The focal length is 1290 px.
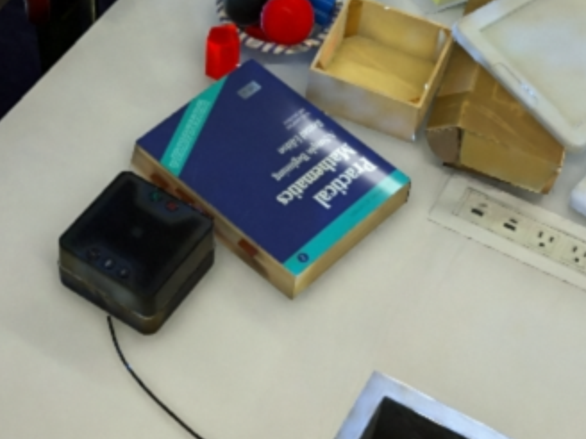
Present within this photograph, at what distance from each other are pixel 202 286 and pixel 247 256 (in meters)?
0.056

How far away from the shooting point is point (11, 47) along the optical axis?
2503 mm

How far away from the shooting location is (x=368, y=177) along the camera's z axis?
1.377 m

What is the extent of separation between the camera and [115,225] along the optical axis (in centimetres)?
128.5

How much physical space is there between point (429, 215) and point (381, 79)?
19.6 cm

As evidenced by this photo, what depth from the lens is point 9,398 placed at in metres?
1.243

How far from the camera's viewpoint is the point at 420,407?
4.173 feet

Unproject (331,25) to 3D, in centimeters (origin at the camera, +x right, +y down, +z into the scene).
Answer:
(4.4, -22.6, 151.1)

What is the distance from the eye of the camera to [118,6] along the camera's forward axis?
155.7cm

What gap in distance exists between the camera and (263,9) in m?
1.475

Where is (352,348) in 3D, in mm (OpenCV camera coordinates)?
(60, 131, 1307)

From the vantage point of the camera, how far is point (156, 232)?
1.284 meters
